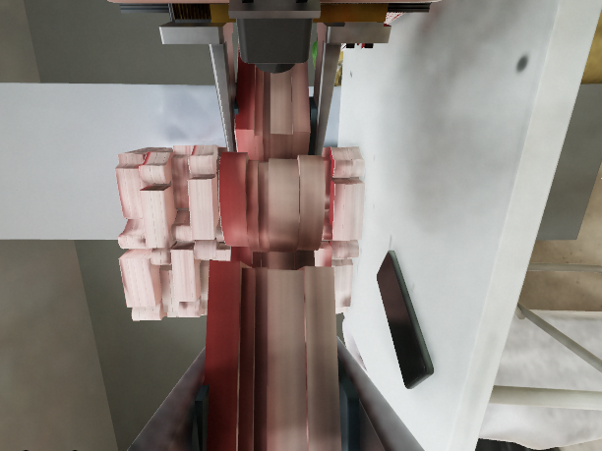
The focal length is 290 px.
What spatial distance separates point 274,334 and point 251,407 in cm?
2.1

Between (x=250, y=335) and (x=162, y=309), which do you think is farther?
(x=162, y=309)

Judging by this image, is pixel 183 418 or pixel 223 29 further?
pixel 223 29

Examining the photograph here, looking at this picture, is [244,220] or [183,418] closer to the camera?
[183,418]

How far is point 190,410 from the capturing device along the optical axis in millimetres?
72

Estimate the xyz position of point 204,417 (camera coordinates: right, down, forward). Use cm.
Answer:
(-2.6, 5.1, 7.6)

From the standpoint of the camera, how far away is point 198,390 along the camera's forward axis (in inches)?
3.13

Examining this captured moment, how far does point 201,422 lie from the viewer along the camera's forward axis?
74 mm

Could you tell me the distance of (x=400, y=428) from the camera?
0.07m

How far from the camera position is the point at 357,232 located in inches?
22.82

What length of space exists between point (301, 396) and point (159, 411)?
39mm

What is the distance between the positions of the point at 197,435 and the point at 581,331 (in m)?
0.96

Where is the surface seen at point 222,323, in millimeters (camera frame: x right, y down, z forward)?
(-24, 29, 85)

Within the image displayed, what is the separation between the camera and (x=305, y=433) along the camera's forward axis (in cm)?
8.4

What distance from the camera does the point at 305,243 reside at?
11.6 cm

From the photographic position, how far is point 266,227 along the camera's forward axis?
0.11 metres
